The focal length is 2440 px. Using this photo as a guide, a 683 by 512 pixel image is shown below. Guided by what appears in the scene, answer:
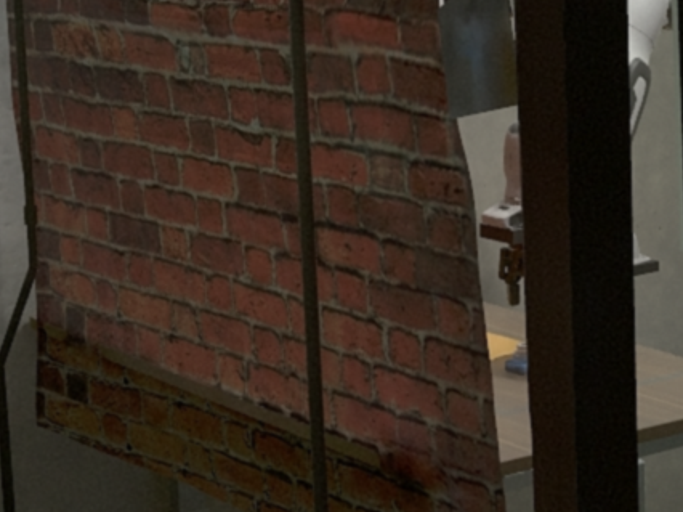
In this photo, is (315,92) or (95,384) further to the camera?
(95,384)

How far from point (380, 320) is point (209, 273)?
557 mm

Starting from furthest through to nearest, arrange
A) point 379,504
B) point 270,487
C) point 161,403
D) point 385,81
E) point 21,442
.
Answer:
point 21,442, point 161,403, point 270,487, point 379,504, point 385,81

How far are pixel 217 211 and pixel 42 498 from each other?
1100mm

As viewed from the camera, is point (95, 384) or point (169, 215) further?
point (95, 384)

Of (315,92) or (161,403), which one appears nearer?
(315,92)

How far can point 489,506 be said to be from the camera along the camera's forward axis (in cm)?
365.9

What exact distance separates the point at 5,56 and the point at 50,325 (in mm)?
545

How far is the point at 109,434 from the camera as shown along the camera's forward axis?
4723mm

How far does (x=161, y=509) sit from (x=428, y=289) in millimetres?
1698

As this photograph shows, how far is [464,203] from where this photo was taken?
140.16 inches

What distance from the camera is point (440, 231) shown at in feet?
11.93

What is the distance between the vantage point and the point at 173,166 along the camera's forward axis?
434.1cm

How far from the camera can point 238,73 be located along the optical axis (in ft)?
13.33

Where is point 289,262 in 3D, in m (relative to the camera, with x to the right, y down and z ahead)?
(-0.086, 0.011, 4.051)

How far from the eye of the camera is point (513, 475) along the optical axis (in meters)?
3.84

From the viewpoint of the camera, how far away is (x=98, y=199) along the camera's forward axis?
15.161 ft

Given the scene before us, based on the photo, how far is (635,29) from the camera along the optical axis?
4.35 metres

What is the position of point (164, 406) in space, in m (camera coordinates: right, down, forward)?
(-0.329, 0.280, 4.539)

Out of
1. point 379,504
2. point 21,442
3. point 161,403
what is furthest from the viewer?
point 21,442

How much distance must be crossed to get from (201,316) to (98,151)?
1.405 feet

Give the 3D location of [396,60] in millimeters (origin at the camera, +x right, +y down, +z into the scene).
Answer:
(82, -289, 3611)

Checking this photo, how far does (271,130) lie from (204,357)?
0.55 m
